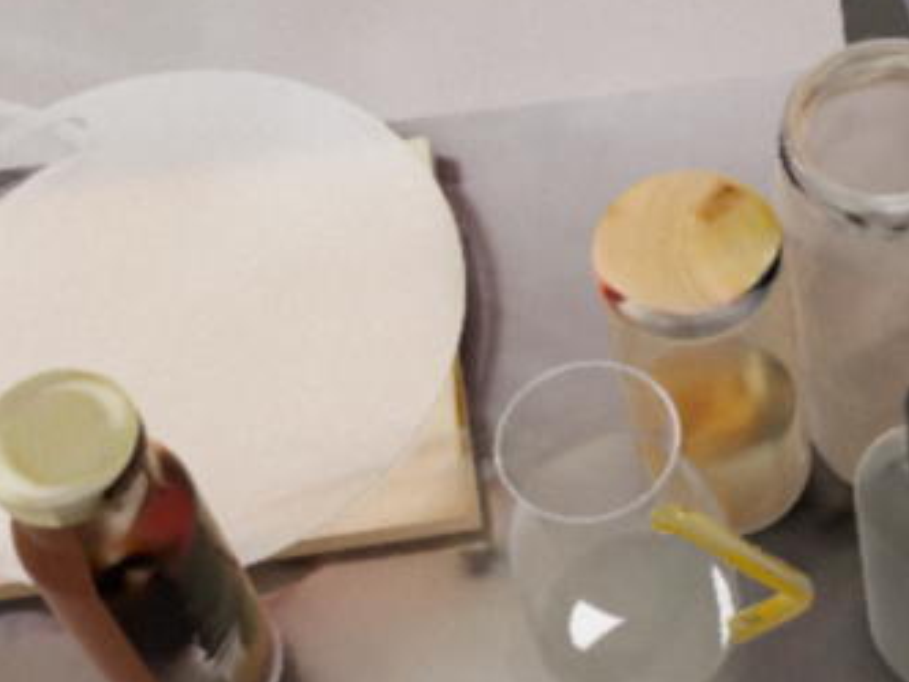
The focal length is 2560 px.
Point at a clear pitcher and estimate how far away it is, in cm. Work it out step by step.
Location: (590, 587)
Endpoints: (523, 605), (699, 471)
Size in the image = sqrt((699 - 523)^2 + (605 - 471)^2) = 221 px
True size ≈ 10.4 cm
Depth = focal length * true size / size in the image = 2560 * 10.4 / 221 = 120.5 cm
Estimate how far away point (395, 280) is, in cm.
138.9
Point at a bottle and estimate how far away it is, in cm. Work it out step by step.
Location: (171, 568)
Endpoints: (82, 649), (237, 559)
Size in the image = sqrt((237 - 82)^2 + (649 - 559)^2) = 179 px
True size ≈ 8.1 cm
Depth = focal length * true size / size in the image = 2560 * 8.1 / 179 = 115.8 cm
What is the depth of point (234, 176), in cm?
143.2
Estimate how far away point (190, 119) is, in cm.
145.5
